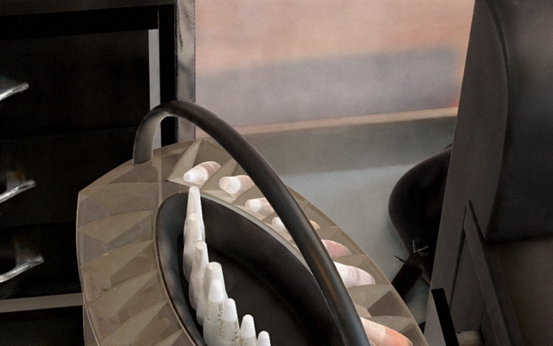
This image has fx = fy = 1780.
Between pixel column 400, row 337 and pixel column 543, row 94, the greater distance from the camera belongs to pixel column 543, row 94.
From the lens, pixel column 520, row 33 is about 1.9 meters away.
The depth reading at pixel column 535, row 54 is 1.9 meters.
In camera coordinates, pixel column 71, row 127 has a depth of 1.8 meters.
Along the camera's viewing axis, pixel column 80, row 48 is 1.7 meters out.
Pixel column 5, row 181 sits 1.9 meters from the camera.
